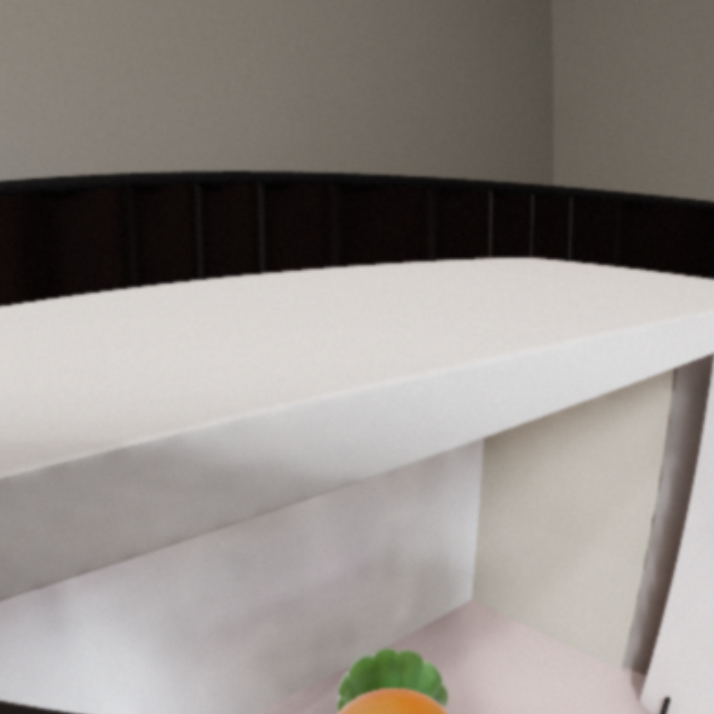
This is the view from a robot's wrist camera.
**In this picture, how far from the camera is the spot at x=536, y=534? In millimeters, please. Return JSON.**
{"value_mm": 237}

**What is the true 3D distance from the spot at x=536, y=534 to the spot at x=275, y=499? In millimeters, please. Return JSON.**
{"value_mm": 196}

**Looking at this photo, what's the depth of the spot at x=172, y=105? In millimeters, please. Return JSON.**
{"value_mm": 1424}

**Work out how far the spot at x=378, y=219 is from the camera's viewpoint. In millimeters, please. Return JSON.**
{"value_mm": 1184}

**Relative to the spot at x=275, y=499, how far back does the spot at x=552, y=525 sit? In millimeters, please. Return JSON.**
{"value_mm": 168}

**Length of the straight line joining the spot at x=378, y=219 and the spot at x=230, y=74? In millimeters, please. Return JSON.**
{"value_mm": 635}

